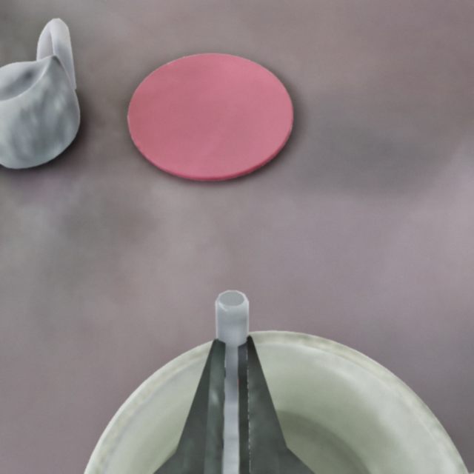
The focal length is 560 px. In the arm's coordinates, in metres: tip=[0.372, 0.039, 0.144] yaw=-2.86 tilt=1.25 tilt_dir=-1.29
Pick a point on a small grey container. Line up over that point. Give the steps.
Small grey container: at (24, 109)
Going straight down, the gripper lands at: (233, 435)
Offset right in the image ≈ -0.100 m
Offset up in the image ≈ 0.141 m
Image right, in the arm's axes = (cos(yaw), sin(yaw)) = (cos(-2.86), sin(-2.86)) = (-0.961, -0.278)
Image up, in the arm's axes = (-sin(yaw), cos(yaw)) = (0.278, -0.961)
Move = offset right × image right + offset up × image up = -0.100 × (-0.961, -0.278) + 0.141 × (0.278, -0.961) = (0.135, -0.108) m
New position = tip + move = (0.372, 0.039) + (0.135, -0.108) = (0.507, -0.069) m
Distance to move = √(0.135² + (-0.108)²) = 0.173 m
Lined up before moving (within 0.02 m)? 0.173 ≥ 0.02, so no
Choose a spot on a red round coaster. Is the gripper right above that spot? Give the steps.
Red round coaster: at (173, 125)
Going straight down, the gripper lands at: (233, 435)
Offset right in the image ≈ -0.034 m
Offset up in the image ≈ 0.161 m
Image right, in the arm's axes = (cos(yaw), sin(yaw)) = (cos(-2.86), sin(-2.86)) = (-0.961, -0.278)
Image up, in the arm's axes = (-sin(yaw), cos(yaw)) = (0.278, -0.961)
Move = offset right × image right + offset up × image up = -0.034 × (-0.961, -0.278) + 0.161 × (0.278, -0.961) = (0.077, -0.145) m
New position = tip + move = (0.372, 0.039) + (0.077, -0.145) = (0.449, -0.106) m
Distance to move = √(0.077² + (-0.145)²) = 0.164 m
Lined up (within 0.02 m)? 0.164 ≥ 0.02, so no
